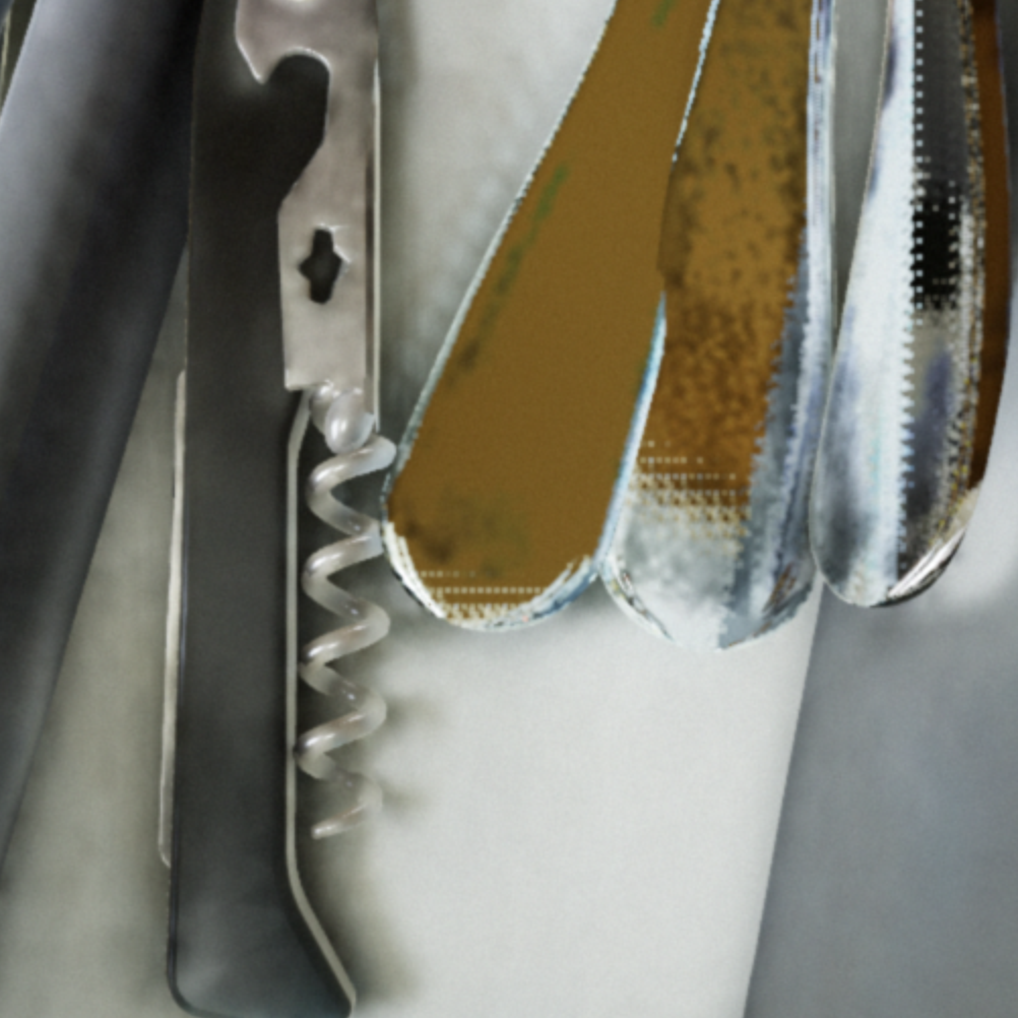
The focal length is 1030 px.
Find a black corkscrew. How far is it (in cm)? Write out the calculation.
Pixel: (285, 31)
Edges: (175, 454), (389, 463)
Size in the image = sqrt((389 - 175)^2 + (463 - 454)^2) = 214 px
True size ≈ 2.4 cm
Distance from the camera = focal length * true size / size in the image = 1030 * 2.4 / 214 = 11.6 cm
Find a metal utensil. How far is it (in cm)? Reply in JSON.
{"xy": [907, 307], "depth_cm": 10.9}
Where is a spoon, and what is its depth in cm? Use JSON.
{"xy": [571, 315], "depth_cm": 11.6}
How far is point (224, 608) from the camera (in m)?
0.110
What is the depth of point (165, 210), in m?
0.124
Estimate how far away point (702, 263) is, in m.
0.117
